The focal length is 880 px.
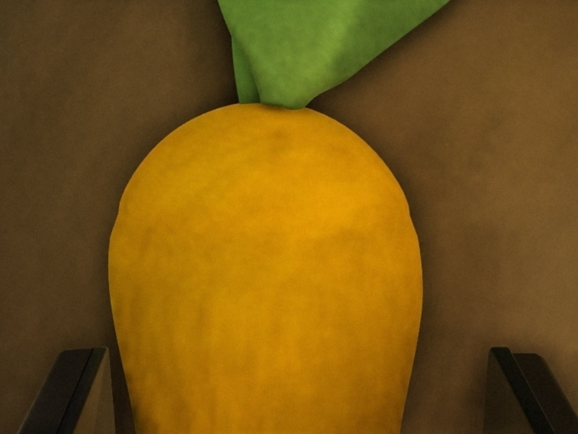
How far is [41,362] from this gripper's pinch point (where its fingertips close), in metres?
0.045

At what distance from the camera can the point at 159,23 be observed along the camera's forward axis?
138 millimetres

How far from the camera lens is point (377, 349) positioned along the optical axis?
10.9 cm

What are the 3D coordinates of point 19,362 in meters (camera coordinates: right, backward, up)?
(-0.045, -0.146, -0.024)

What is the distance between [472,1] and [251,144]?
46mm

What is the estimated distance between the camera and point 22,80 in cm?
14.4

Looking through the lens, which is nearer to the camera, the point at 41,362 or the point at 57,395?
the point at 57,395

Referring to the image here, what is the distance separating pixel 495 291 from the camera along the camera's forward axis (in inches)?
5.28

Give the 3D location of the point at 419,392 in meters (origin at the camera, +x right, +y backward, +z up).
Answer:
(0.020, -0.138, -0.027)

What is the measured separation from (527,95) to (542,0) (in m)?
0.014

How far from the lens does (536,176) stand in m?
0.131

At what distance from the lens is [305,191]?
0.103m

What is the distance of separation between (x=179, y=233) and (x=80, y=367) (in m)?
0.026

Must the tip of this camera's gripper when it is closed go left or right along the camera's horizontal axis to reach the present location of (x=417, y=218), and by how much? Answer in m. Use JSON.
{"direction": "right", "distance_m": 0.018}

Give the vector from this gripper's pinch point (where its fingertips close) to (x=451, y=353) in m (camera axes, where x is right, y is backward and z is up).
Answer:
(0.024, -0.006, 0.007)

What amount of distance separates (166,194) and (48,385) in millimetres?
29

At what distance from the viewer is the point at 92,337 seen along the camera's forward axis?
144 millimetres

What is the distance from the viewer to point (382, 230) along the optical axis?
0.107 meters

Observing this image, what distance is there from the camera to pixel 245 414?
0.107 metres

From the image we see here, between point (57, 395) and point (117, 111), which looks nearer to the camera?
point (57, 395)

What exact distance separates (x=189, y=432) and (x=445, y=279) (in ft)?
0.156

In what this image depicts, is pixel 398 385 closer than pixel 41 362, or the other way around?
pixel 398 385

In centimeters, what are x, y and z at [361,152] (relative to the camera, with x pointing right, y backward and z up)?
(0.9, -11.1, 0.8)

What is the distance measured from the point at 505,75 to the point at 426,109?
1.2 cm
